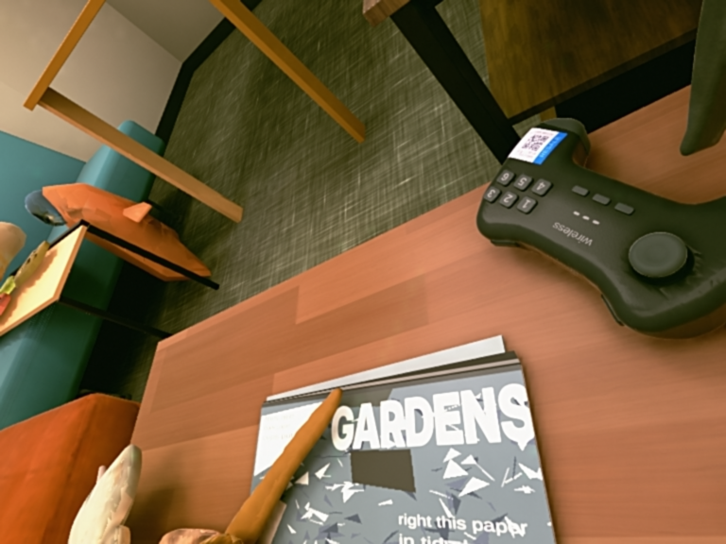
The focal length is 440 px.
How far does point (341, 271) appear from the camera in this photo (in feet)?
1.330

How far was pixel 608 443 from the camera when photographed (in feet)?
0.699

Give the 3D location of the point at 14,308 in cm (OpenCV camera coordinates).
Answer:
(-116.9, 12.2, 146.0)

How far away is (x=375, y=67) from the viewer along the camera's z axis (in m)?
1.549

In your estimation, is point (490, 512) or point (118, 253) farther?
point (118, 253)

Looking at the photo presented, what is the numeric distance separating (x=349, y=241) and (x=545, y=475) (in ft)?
3.346

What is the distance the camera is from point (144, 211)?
1.493 meters

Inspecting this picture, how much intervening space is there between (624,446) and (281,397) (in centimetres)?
26.4

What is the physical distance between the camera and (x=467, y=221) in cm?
33.2

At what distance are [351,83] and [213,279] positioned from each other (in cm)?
90.5

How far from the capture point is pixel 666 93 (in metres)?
0.534

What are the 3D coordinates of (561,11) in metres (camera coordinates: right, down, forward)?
(0.231, -0.302, 0.504)

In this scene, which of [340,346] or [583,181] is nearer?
[583,181]

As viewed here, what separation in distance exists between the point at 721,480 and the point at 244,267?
4.882 ft

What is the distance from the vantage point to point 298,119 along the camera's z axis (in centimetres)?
179.3

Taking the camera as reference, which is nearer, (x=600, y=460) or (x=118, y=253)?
(x=600, y=460)

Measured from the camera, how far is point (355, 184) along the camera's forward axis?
131.6 centimetres
